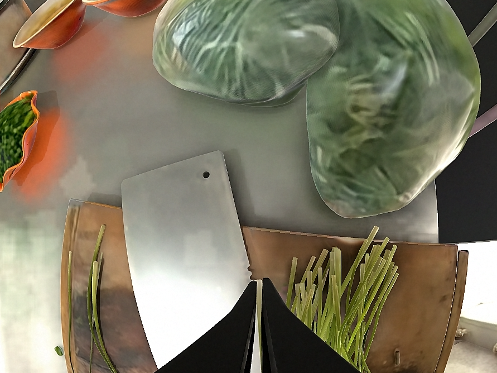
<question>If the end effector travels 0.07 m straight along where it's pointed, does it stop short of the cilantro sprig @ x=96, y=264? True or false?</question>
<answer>False</answer>
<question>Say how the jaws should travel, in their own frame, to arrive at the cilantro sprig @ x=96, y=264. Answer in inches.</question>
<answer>Go 5 in to the left, 1 in down and 2 in forward.</answer>
